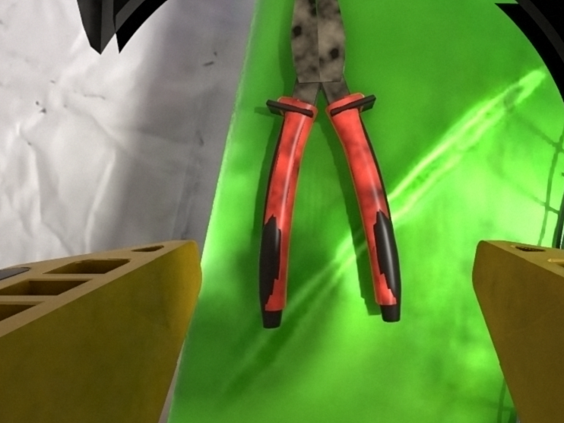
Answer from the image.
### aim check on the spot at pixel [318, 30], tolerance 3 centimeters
No.

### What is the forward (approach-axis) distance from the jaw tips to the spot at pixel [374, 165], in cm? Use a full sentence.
Along the gripper's pointing direction, the spot at pixel [374, 165] lies ahead of the fingertips by 7.7 centimeters.

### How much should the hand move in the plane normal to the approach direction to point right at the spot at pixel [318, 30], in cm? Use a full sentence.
The sideways and vertical offset from the gripper's axis to the spot at pixel [318, 30] is 0.8 centimeters left and 5.4 centimeters up.

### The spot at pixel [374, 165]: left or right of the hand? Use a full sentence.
The spot at pixel [374, 165] is positioned to the gripper's right.

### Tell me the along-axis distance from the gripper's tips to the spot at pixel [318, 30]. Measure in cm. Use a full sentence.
The forward offset of the spot at pixel [318, 30] from the gripper's fingertips along the tool axis is 11.0 centimeters.

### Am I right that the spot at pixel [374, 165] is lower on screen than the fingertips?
No.

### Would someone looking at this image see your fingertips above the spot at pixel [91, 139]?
No.

